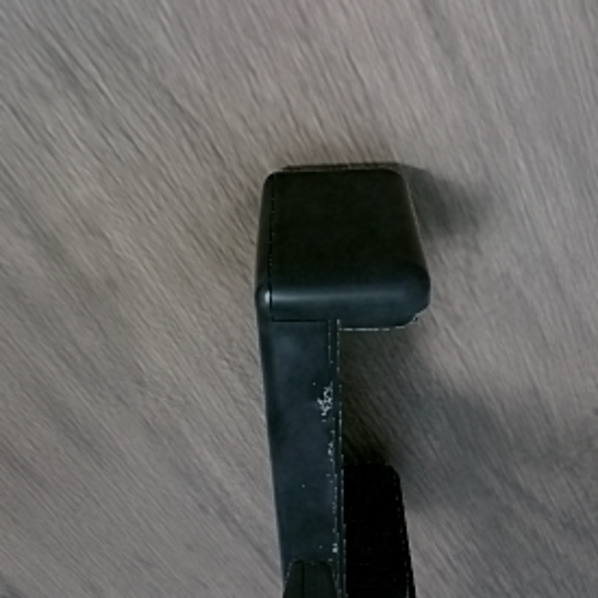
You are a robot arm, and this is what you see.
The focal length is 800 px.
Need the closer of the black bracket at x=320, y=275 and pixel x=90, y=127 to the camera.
The black bracket at x=320, y=275
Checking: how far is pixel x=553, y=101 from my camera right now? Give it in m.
0.13 m
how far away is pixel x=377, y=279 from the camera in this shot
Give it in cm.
11 cm
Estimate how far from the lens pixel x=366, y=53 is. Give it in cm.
12 cm
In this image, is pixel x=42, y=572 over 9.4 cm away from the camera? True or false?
True
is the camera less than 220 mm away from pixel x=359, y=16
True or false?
True
